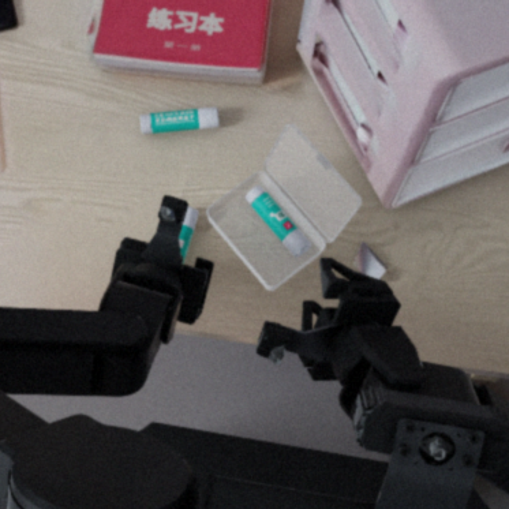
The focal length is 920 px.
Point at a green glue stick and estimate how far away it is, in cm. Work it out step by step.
Pixel: (296, 246)
Opposite edges: (266, 207), (304, 252)
Size in the image = sqrt((304 - 266)^2 + (252 - 207)^2) = 59 px
Actual size: about 7.1 cm
Distance from the camera = focal length * actual size / size in the image = 920 * 7.1 / 59 = 110.7 cm
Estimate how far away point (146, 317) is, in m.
0.892
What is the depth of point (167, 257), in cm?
98.5
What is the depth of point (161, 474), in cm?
60.6
